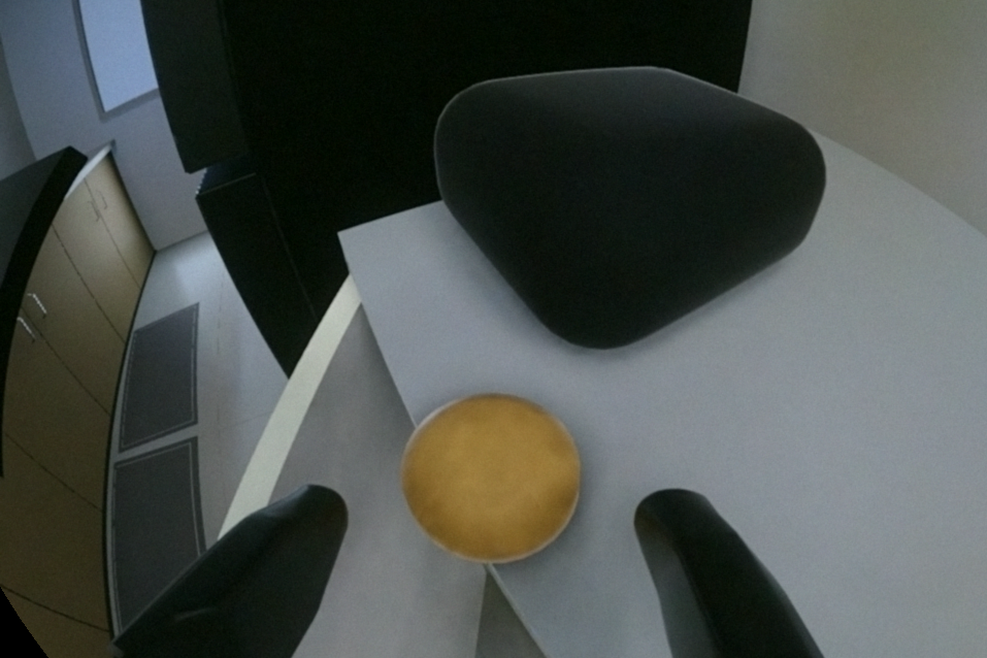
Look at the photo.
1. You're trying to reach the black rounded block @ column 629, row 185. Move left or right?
Right.
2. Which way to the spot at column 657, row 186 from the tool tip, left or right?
Right.
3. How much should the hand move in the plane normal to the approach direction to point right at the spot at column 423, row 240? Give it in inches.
Left: 2.1 inches and up: 2.3 inches.
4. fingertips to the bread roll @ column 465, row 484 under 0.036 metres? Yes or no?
Yes.
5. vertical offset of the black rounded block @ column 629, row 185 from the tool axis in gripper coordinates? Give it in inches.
Up: 3.1 inches.
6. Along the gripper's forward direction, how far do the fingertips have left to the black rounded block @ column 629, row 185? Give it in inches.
1.8 inches.
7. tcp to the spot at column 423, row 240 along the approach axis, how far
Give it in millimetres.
165 millimetres.
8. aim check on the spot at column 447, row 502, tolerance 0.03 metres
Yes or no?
Yes.
